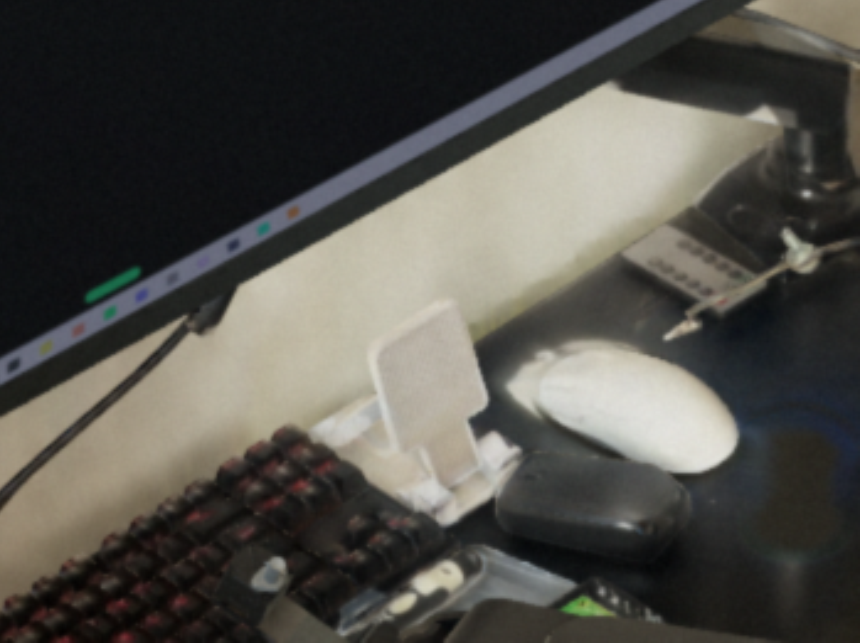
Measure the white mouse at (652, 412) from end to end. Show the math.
Physical size ≈ 11.0 cm
Opposite edges: (551, 367), (733, 448)
Size in pixels = √((733 - 551)² + (448 - 367)²) = 199 px
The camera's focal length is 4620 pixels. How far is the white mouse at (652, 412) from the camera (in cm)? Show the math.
Distance from the camera = focal length · physical size / size in pixels = 4620 · 11.0 / 199 = 255.4 cm
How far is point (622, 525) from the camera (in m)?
2.356
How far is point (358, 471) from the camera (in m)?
2.396
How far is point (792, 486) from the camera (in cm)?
240.6
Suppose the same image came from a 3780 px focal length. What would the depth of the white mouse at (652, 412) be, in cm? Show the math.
Distance from the camera = focal length · physical size / size in pixels = 3780 · 11.0 / 199 = 208.9 cm
